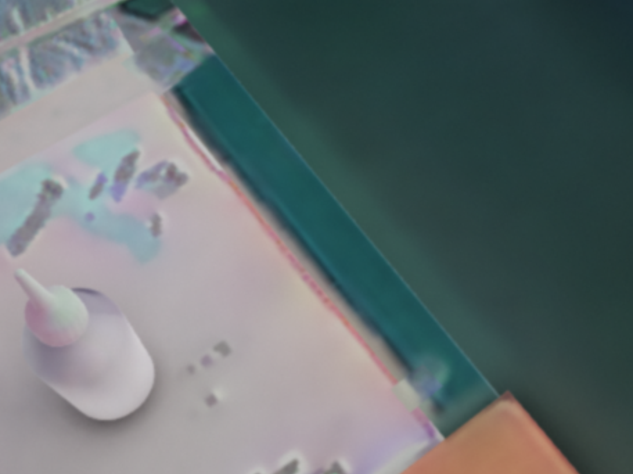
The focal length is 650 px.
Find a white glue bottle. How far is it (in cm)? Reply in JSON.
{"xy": [90, 379], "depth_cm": 20.6}
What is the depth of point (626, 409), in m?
0.267
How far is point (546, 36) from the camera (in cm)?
34.4
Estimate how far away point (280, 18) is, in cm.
35.1
